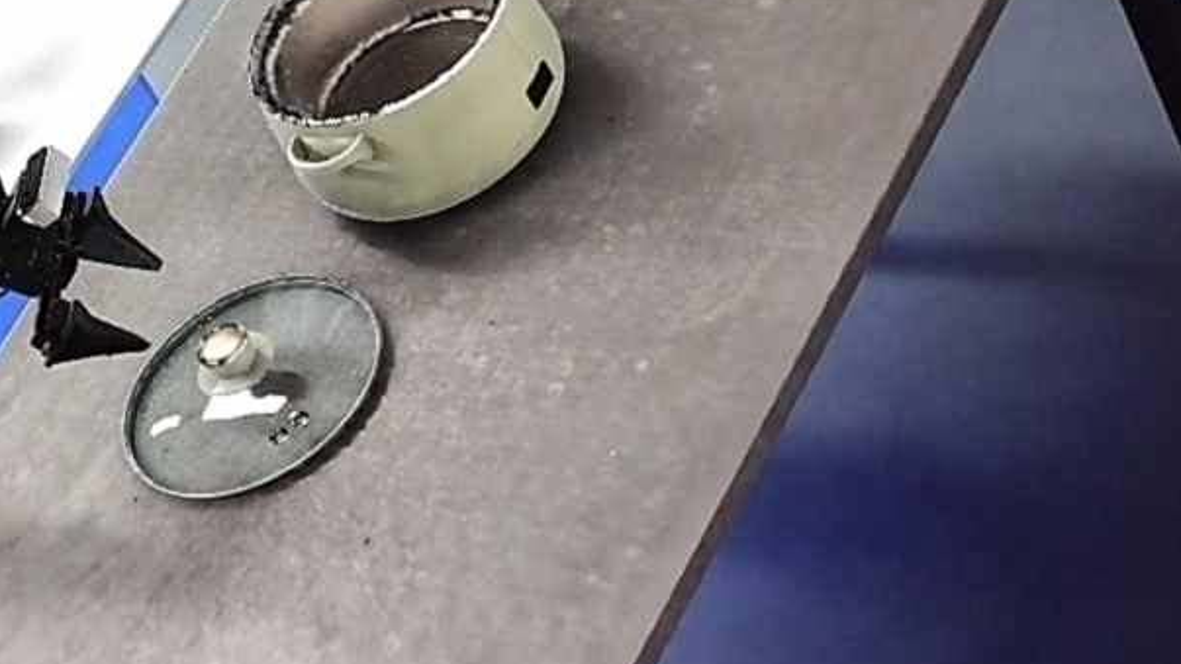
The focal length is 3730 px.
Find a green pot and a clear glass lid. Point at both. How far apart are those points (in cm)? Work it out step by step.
Green pot: pixel (378, 116), depth ≈ 300.0 cm
Clear glass lid: pixel (294, 318), depth ≈ 304.5 cm
Gap in the image plane ≈ 17.6 cm
Depth gap = 304.5 − 300.0 = 4.5 cm
Straight-line distance = √(gap in the image plane² + depth gap²) = √(17.6² + 4.5²) = 18.2 cm
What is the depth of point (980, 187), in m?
3.936
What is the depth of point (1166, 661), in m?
3.416
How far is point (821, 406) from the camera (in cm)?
382.7
